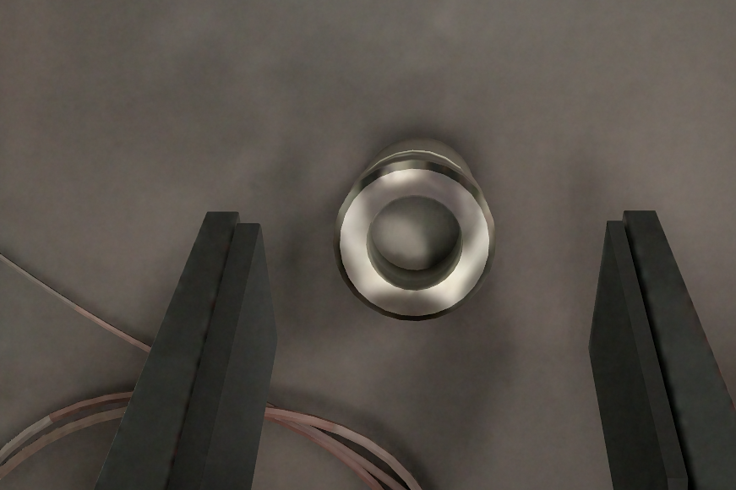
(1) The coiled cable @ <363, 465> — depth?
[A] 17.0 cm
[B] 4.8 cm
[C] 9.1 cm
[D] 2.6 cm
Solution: A
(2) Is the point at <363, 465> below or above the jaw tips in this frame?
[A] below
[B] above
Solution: A
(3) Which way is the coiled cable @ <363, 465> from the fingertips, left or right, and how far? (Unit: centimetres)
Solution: 1.3 cm to the left
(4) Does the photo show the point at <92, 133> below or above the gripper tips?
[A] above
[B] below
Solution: A
